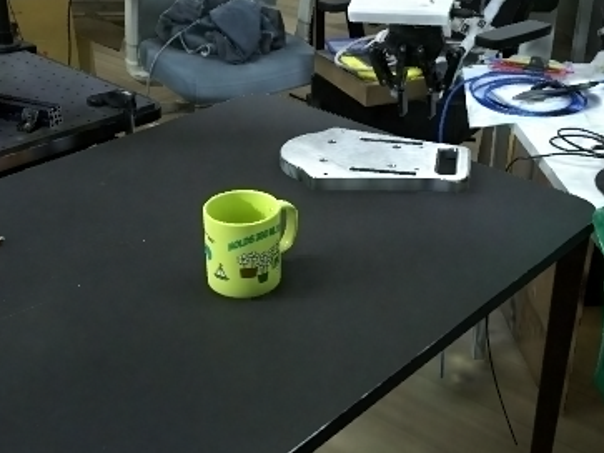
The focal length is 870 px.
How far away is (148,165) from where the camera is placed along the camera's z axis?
1304 millimetres

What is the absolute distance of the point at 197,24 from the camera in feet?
8.615

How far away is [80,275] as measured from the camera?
103.3 cm

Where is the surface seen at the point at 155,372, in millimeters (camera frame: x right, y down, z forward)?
(-145, 145, 872)

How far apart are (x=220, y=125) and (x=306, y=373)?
671 millimetres

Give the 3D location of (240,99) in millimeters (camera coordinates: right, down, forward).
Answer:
(-109, -227, 1554)

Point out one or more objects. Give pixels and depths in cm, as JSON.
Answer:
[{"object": "crumpled dark cloth", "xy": [238, 34], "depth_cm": 255.3}, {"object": "silver metal plate", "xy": [375, 165], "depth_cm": 125.5}, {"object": "yellow green mug", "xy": [248, 262], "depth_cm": 96.4}]

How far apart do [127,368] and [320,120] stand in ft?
2.293

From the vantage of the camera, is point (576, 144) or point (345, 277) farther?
point (576, 144)

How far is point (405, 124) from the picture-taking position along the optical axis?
2.383 meters

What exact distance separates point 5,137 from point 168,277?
1.594 ft

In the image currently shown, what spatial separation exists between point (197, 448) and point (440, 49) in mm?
653

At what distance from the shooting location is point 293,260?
106.0 cm

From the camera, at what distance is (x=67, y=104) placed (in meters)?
1.487

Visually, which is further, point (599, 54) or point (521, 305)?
point (521, 305)

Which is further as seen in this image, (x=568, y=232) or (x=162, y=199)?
(x=162, y=199)

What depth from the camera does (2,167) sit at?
1.323 m

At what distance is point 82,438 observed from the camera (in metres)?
0.789
